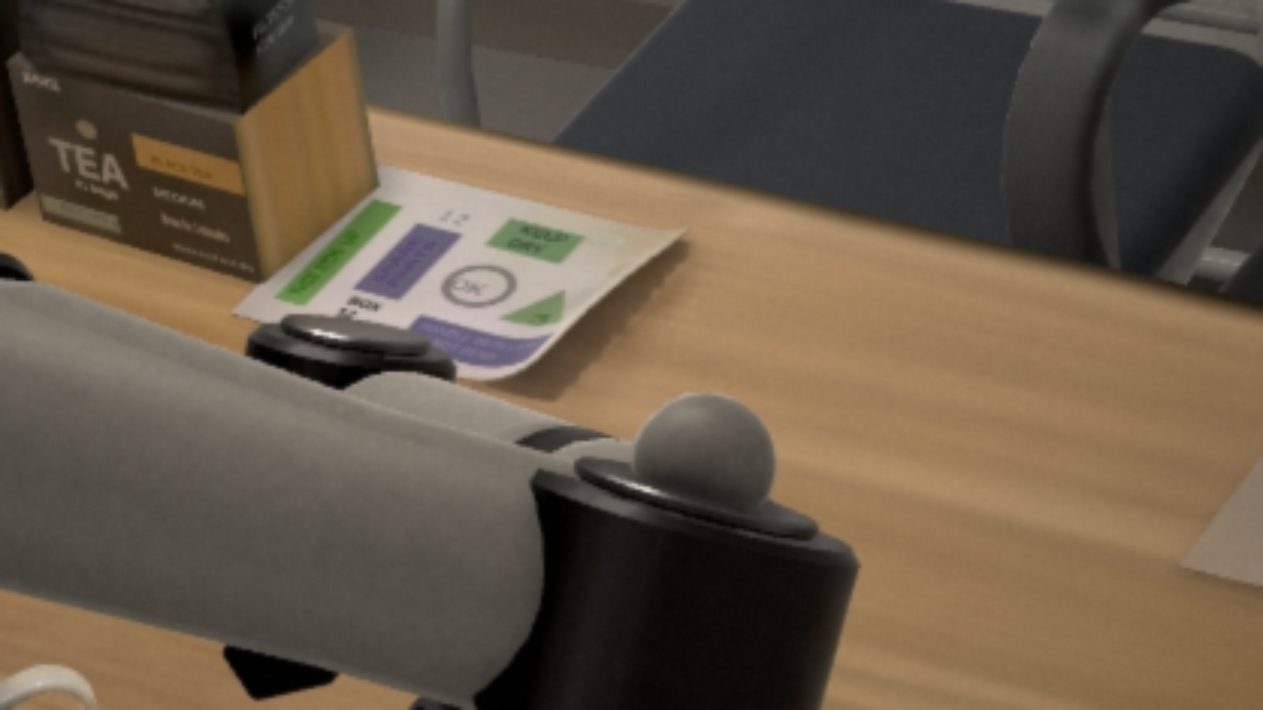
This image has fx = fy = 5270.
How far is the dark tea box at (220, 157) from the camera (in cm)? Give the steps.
Physical size: about 17.1 cm
Edge pixels: (33, 179), (371, 141)
Size in the image = sqrt((371 - 33)^2 + (179 - 141)^2) = 340 px
Depth = focal length * physical size / size in the image = 5270 * 17.1 / 340 = 265.1 cm
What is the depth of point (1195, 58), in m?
3.38
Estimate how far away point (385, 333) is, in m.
1.58
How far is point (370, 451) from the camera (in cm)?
130.7
